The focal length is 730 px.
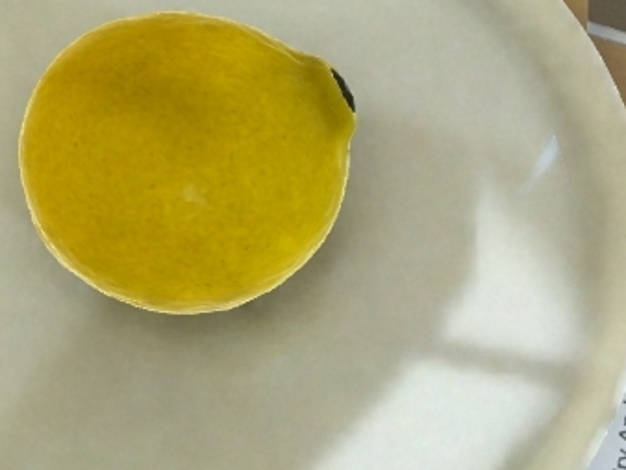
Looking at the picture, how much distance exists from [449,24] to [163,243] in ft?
0.43

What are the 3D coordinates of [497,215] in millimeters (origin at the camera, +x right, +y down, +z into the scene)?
(50, -5, 195)

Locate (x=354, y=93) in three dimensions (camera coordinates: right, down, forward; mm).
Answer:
(13, -41, 209)

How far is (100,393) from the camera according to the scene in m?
0.17

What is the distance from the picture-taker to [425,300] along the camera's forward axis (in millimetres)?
184

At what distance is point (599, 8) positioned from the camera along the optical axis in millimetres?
417

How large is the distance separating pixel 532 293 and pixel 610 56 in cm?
13.8

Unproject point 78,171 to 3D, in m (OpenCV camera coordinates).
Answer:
(-0.044, -0.012, 0.131)

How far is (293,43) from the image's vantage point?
215 millimetres

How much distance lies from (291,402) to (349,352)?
0.74 inches

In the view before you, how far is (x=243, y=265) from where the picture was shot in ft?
0.46

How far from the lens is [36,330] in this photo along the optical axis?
0.580 ft

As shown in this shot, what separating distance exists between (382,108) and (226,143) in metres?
0.09

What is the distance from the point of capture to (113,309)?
0.18 m

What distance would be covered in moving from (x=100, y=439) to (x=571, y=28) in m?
0.17

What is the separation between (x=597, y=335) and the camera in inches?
6.98

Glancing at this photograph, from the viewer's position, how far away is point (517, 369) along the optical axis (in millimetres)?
178
